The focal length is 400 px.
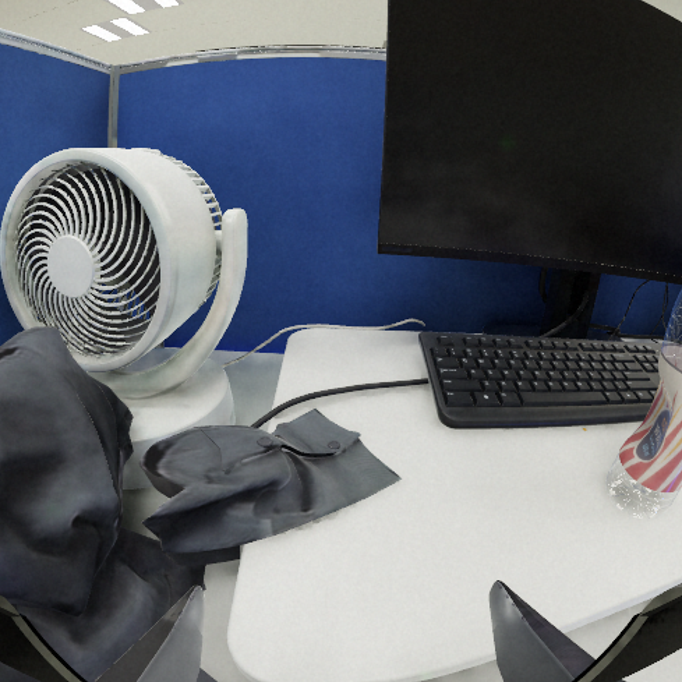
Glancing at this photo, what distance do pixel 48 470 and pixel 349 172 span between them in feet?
1.582

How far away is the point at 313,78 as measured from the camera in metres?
0.452

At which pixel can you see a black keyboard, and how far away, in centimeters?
(552, 366), 41.1 centimeters

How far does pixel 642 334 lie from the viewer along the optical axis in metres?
0.603

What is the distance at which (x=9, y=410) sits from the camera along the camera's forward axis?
15.9 cm

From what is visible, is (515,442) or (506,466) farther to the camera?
(515,442)

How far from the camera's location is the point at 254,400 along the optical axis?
48.1 centimetres

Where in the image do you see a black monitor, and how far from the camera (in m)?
[486,82], 0.321 m

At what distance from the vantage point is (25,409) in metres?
0.168

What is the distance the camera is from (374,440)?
0.335 m

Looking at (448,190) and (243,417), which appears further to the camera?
(243,417)

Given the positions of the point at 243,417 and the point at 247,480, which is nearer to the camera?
the point at 247,480

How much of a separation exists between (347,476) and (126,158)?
299mm

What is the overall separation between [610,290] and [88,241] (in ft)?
2.377

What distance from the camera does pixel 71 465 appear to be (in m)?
0.170

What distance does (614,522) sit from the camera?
234mm

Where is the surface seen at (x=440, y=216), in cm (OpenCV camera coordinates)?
(10.1, -12.5, 38.3)

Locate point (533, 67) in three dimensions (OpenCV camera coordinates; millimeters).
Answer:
(201, -277, 310)

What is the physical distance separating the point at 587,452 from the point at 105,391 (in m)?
0.431
